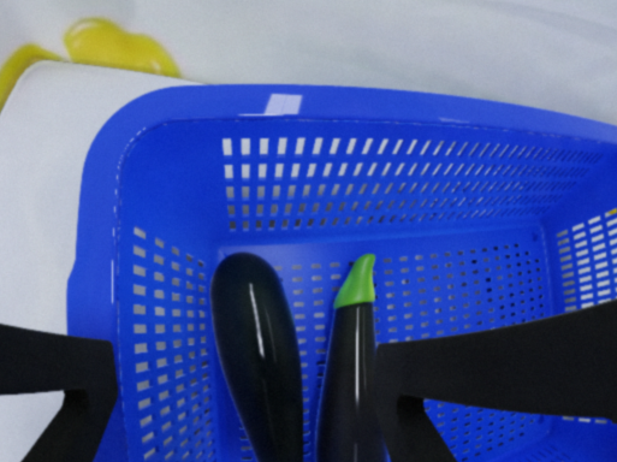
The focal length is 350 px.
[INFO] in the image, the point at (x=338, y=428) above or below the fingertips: below
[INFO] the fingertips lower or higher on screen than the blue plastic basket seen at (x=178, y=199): lower
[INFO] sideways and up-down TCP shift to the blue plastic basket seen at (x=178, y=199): left 3.4 cm, up 4.3 cm
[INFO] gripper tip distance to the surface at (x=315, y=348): 14.9 cm
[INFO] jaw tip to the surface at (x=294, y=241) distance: 15.4 cm
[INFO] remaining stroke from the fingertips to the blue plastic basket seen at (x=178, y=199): 9.0 cm
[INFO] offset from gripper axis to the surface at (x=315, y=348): right 3.8 cm, down 4.7 cm
